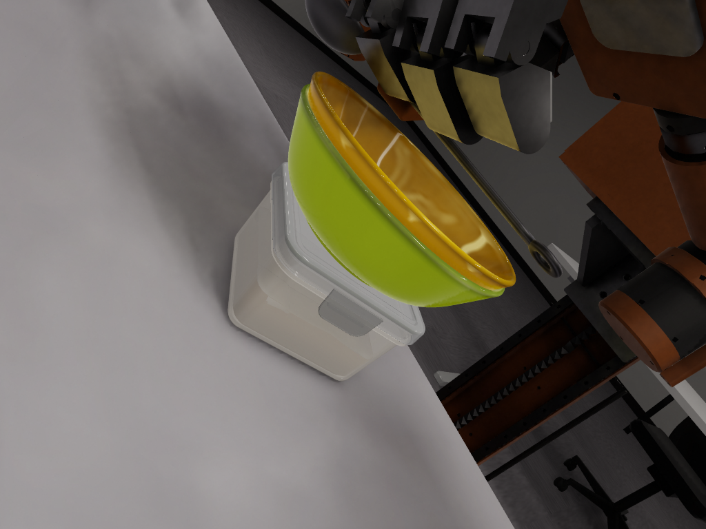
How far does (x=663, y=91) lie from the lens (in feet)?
0.939

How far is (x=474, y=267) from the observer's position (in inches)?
8.99

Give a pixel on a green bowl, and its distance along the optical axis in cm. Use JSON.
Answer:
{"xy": [396, 277], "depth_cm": 23.9}

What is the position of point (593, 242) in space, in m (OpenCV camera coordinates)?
(0.312, -0.029, 0.687)

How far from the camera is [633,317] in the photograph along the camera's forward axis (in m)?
0.376

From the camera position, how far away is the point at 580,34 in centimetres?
30.3

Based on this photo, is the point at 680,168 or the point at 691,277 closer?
the point at 680,168

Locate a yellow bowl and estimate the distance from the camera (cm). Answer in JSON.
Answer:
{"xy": [441, 219], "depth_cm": 34.2}

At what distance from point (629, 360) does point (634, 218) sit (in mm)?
272

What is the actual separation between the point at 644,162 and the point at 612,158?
0.036 meters

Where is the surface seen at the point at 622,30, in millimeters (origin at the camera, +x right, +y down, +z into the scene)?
(137, -119, 270)

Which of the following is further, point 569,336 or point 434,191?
point 569,336

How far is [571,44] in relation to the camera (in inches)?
12.51

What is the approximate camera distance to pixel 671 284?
37.3 cm

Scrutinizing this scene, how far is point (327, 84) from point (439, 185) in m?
0.104

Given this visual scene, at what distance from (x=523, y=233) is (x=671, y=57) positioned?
0.375ft

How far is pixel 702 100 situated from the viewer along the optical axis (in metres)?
0.268

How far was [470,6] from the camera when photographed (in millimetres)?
191

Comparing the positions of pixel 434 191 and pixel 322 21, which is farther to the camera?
pixel 434 191
